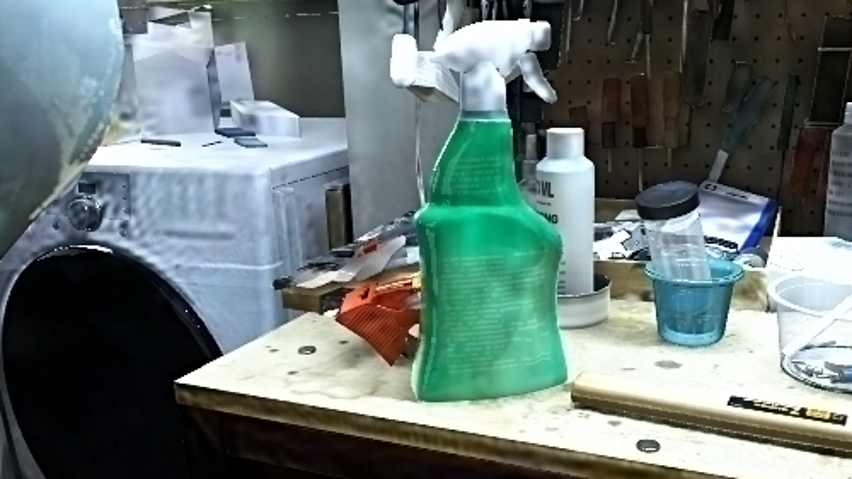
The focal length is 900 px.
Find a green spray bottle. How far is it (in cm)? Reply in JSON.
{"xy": [512, 323], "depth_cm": 64.3}
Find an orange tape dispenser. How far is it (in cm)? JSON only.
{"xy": [370, 317], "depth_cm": 70.9}
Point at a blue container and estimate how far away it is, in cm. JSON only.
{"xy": [689, 304], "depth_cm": 72.9}
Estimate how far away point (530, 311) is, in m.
0.647
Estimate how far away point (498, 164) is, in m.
0.619
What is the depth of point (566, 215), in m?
0.780
